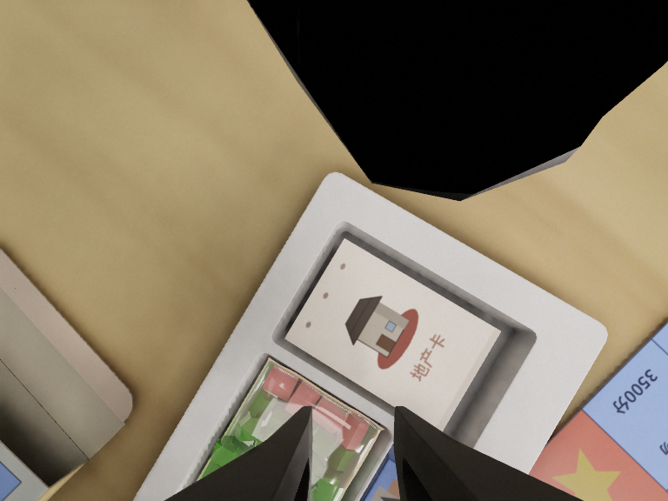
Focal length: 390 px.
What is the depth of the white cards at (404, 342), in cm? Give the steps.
Actual size ~ 6.5 cm
Edges: (314, 289), (470, 382)
Size in the image = sqrt((470 - 314)**2 + (382 - 289)**2) = 182 px
Distance from the camera = focal length * actual size / size in the image = 390 * 6.5 / 182 = 13.9 cm
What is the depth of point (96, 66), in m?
0.166
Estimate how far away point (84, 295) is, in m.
0.163
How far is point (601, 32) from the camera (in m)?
0.020
